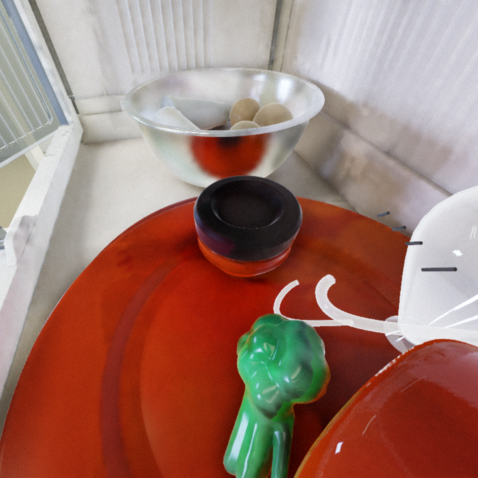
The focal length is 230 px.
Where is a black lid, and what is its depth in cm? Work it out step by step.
Location: (251, 217)
Edges: (194, 218), (302, 218)
Size in pixels = 302 - 194 = 108 px
Real size ≈ 6.2 cm
Depth = focal length · real size / size in pixels = 230 · 6.2 / 108 = 13.2 cm
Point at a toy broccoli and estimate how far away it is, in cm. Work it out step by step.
Location: (274, 378)
Edges: (270, 472), (288, 319)
Size in pixels = √((288 - 270)² + (472 - 319)²) = 154 px
Real size ≈ 5.4 cm
Depth = focal length · real size / size in pixels = 230 · 5.4 / 154 = 8.1 cm
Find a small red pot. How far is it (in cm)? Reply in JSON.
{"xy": [253, 269], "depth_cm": 13.9}
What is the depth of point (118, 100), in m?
0.299
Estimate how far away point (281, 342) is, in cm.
8.5
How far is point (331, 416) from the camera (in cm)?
10.9
